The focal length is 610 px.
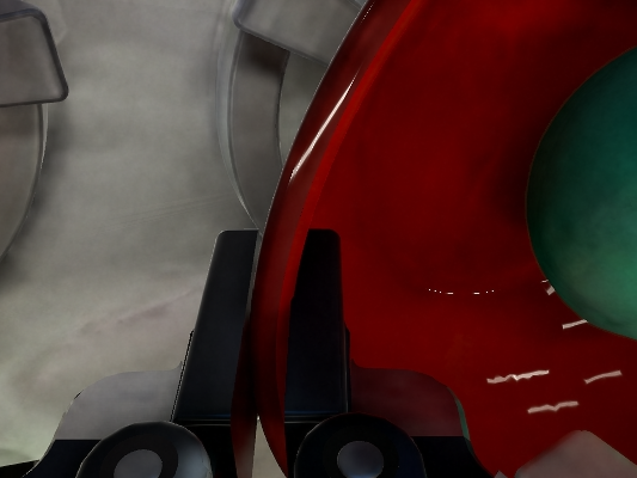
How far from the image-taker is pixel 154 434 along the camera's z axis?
5.7 centimetres

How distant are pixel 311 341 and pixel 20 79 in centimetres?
8.0

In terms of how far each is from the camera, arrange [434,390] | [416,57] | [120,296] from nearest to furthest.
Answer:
[434,390] → [416,57] → [120,296]

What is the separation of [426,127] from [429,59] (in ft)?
0.049

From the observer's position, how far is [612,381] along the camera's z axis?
0.162 metres

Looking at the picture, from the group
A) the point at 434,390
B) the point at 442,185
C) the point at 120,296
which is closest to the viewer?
the point at 434,390

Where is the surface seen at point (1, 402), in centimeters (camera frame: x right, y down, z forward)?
(-9.3, 4.8, 18.0)

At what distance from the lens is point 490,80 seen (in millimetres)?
130

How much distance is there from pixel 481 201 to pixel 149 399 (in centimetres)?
10.3

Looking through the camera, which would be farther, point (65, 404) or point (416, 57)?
point (65, 404)

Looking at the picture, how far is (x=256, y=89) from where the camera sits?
14.3cm

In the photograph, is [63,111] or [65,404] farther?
[65,404]

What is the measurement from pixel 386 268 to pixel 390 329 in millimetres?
14

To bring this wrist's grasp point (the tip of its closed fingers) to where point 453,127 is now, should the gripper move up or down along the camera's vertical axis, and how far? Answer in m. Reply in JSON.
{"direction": "up", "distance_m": 0.031}

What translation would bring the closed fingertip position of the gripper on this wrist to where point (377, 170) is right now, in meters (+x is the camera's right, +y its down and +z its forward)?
(0.018, -0.021, 0.034)

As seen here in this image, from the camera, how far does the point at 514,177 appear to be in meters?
0.147

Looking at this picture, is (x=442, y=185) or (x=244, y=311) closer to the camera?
(x=244, y=311)

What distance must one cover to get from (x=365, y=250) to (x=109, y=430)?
8.3cm

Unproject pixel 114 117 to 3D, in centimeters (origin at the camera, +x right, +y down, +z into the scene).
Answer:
(-4.9, -2.9, 14.7)

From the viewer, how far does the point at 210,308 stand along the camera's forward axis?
75 millimetres

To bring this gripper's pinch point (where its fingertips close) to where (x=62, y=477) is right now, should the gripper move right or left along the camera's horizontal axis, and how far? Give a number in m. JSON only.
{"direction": "left", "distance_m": 0.019}

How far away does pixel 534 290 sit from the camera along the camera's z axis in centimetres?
16.7

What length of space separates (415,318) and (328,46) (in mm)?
68

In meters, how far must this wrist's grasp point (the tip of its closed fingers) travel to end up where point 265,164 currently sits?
0.062

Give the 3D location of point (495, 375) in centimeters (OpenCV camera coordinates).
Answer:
(4.6, 3.6, 15.9)

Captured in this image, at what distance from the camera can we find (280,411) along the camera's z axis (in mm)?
86

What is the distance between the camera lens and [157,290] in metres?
0.178
